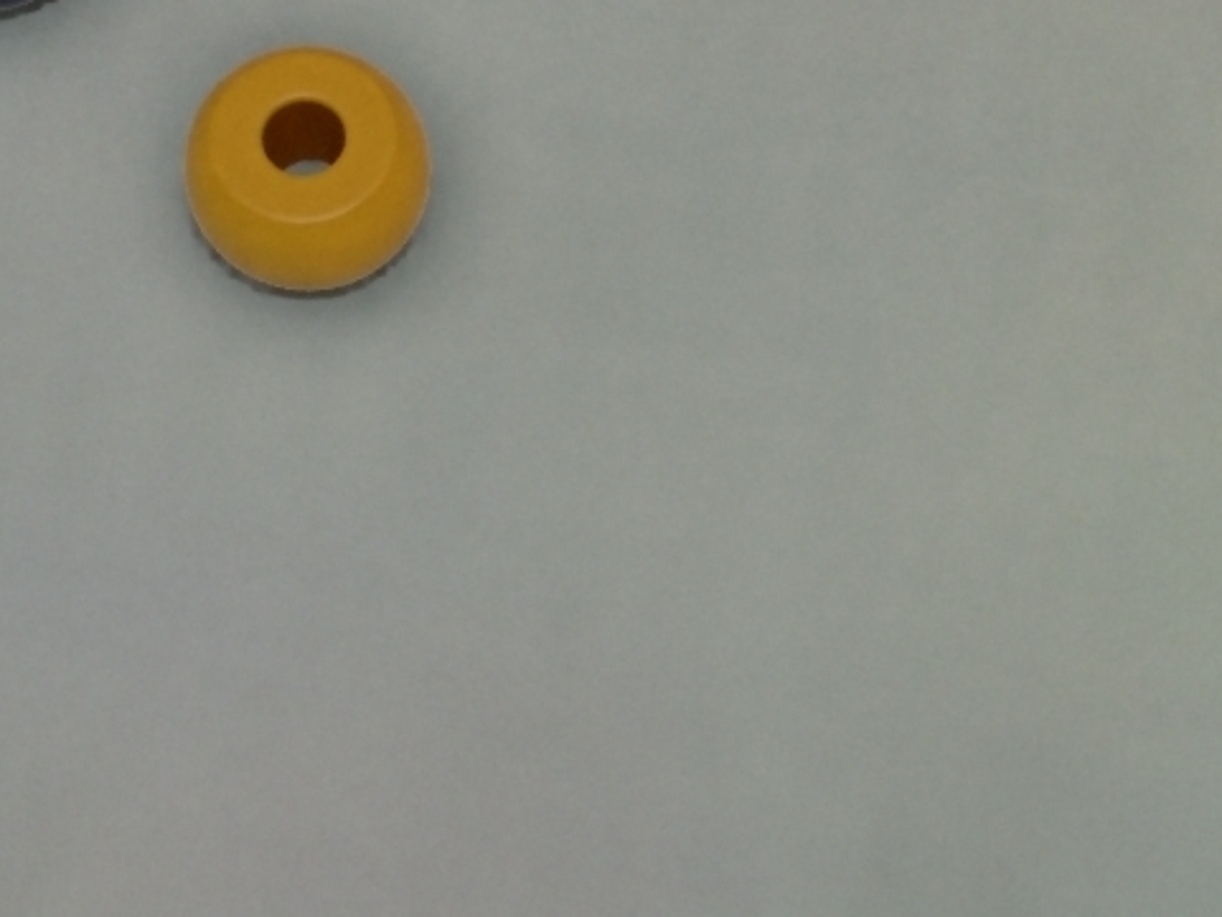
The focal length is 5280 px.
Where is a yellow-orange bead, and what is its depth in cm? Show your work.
Position in the image: (252, 107)
Edges: (221, 254), (393, 81)
Apparent size = √((393 - 221)² + (254 - 81)²) = 244 px
Physical size ≈ 3.1 cm
Depth = focal length × physical size / apparent size = 5280 × 3.1 / 244 = 67.1 cm
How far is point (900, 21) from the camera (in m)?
0.695
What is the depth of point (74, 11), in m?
0.696
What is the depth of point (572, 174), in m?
0.686
